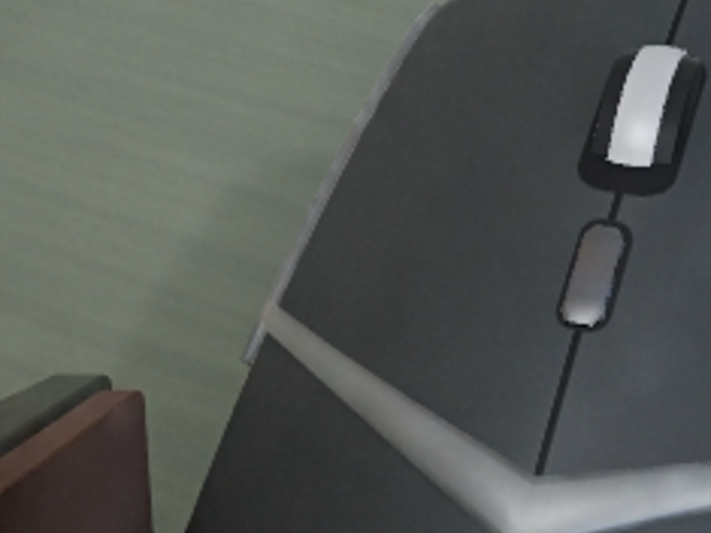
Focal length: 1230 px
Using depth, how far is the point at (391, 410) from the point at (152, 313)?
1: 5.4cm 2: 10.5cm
2
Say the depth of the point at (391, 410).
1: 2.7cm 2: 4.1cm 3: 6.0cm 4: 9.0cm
4
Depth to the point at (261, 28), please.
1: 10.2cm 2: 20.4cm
2
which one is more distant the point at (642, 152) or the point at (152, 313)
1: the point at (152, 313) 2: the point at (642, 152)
1
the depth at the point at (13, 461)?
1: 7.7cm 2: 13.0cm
1
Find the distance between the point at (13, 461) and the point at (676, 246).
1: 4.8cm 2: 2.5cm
1
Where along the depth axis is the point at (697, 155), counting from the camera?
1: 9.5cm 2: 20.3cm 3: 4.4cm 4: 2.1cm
1
